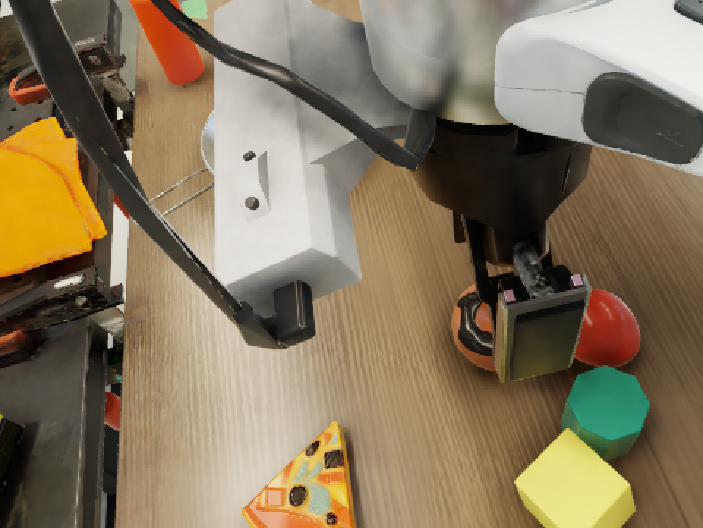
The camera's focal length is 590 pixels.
> whats closer to the camera the surface at (472, 358) or the green octagonal block at (609, 411)
the green octagonal block at (609, 411)
> whats closer to the camera the surface at (85, 493) or the surface at (503, 60)
the surface at (503, 60)
> whats closer to the camera the surface at (573, 143) or the surface at (692, 349)
the surface at (573, 143)
> What distance is the surface at (659, 176) from the camera at?
~40.8 centimetres
